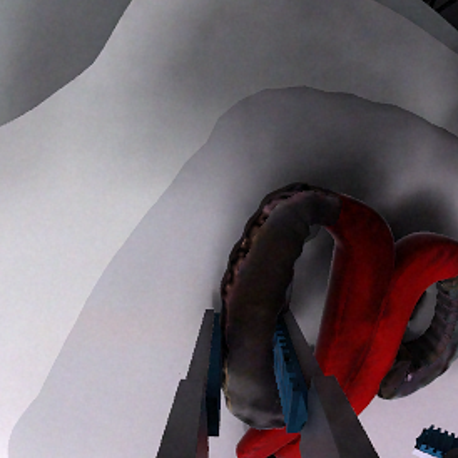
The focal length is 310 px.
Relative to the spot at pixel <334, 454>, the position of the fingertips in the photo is higher.
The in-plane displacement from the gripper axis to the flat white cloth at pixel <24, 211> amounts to 0.098 m left and 0.046 m up.
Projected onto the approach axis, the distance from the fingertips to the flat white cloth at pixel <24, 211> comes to 0.010 m.
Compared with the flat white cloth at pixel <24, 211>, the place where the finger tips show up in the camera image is lower.
